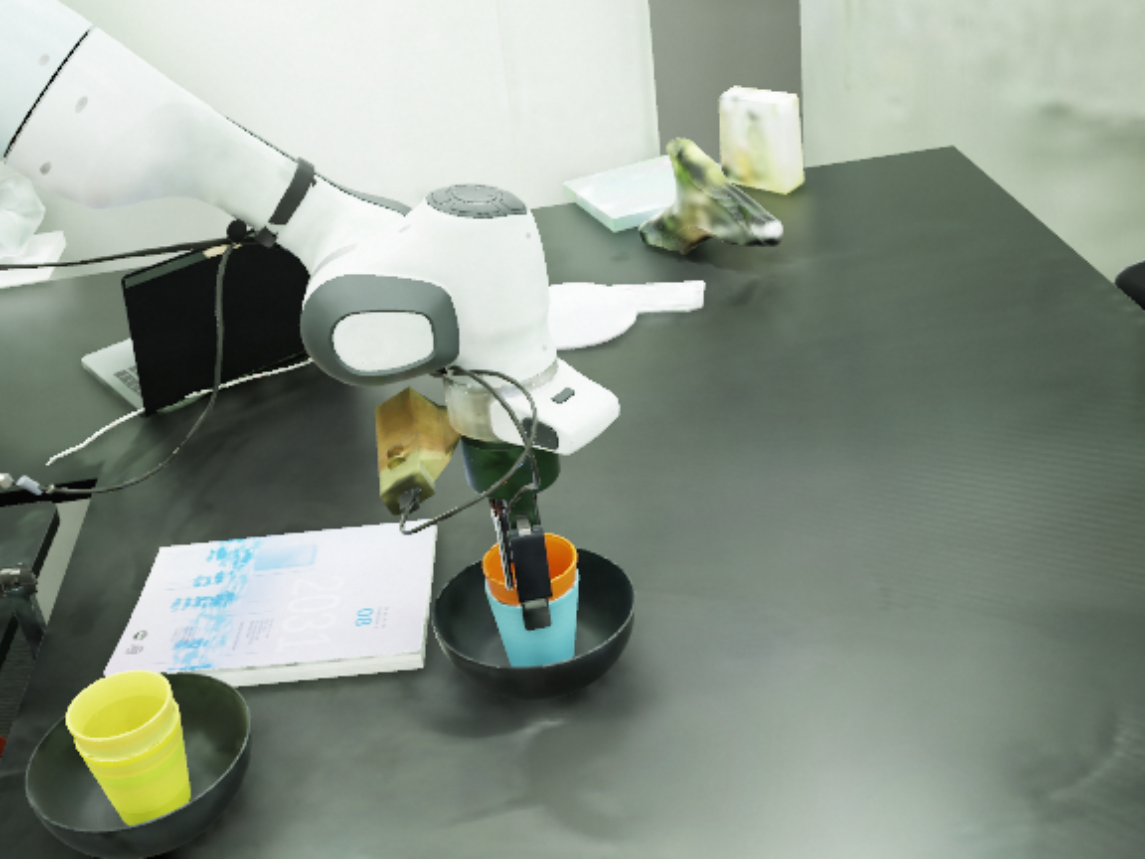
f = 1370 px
What is the width of the pale upright packet at (774, 140)? I need it in feet. Number only. 0.4
Please compare the white round paddle board at (573, 307) and the yellow cup at (112, 708) and say which is nearer to the camera. yellow cup
What's the distance from my viewpoint to the pale upright packet at (774, 140)? I need it in feet. Number only. 6.5
Does the width of the yellow cup at (112, 708) exceed 0.45 feet? no
